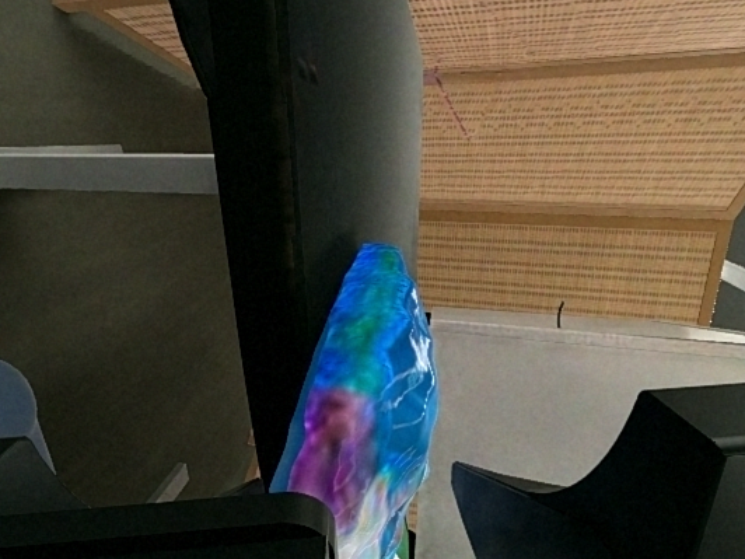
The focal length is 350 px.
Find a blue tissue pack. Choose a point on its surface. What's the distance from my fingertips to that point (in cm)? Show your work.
Where the fingertips would meet: at (359, 478), depth ≈ 13.7 cm
Blue tissue pack: at (380, 362), depth ≈ 11.1 cm
Forward = object depth − fingertip depth = 11.1 − 13.7 = -2.6 cm
Right of the fingertips ≈ 0.7 cm
Down from the fingertips ≈ -5.6 cm
Total distance = √(forward² + right² + down²) = √((-2.6)² + 0.7² + (-5.6)²) = 6.2 cm
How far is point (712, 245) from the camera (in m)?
1.134
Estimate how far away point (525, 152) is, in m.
1.090
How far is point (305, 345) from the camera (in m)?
0.128
